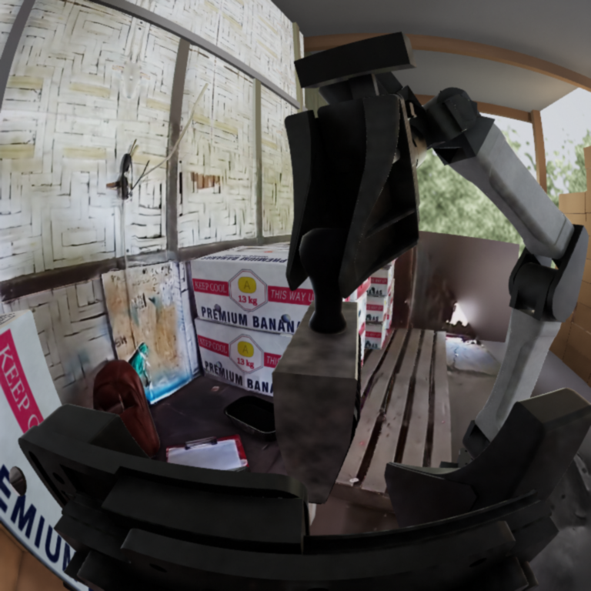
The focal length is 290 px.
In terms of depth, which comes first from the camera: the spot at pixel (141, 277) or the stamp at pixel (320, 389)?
the stamp at pixel (320, 389)
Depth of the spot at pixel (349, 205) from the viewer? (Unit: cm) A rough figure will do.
21 cm
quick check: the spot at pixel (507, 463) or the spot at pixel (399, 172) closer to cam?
the spot at pixel (507, 463)
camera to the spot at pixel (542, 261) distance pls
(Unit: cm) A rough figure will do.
30 cm
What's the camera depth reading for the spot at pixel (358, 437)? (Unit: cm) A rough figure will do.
136 cm
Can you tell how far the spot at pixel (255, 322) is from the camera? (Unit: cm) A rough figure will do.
94 cm
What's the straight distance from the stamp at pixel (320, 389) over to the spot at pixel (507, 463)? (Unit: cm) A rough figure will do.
9 cm
